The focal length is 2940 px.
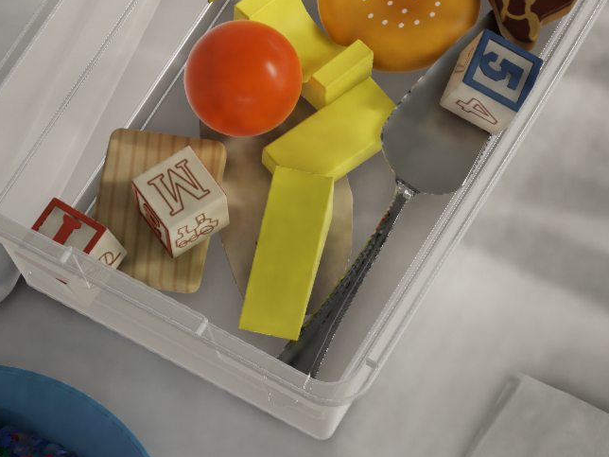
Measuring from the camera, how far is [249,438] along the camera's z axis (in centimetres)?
125.0

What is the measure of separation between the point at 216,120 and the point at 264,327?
94 mm

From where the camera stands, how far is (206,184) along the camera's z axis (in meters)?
1.251

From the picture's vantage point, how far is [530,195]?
4.260 ft

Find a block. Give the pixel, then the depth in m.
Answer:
[190,192], 1.250 m

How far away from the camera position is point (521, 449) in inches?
48.85

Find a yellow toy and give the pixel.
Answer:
(273, 279)

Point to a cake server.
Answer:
(414,149)

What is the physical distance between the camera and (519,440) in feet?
4.078

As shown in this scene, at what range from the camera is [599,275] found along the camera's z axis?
1281 millimetres

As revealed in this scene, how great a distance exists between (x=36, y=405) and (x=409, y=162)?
0.205 metres

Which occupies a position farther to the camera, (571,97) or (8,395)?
(571,97)

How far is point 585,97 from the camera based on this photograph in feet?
4.328

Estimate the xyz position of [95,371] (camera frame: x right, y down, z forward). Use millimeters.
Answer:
(-90, 61, 1263)

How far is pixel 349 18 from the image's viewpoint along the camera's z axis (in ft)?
4.319

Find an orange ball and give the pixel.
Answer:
(234, 83)

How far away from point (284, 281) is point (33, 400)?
12.5cm

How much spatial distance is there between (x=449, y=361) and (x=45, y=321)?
6.92 inches

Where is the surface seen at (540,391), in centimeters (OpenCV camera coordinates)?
(10.1, 6.9, 125.3)
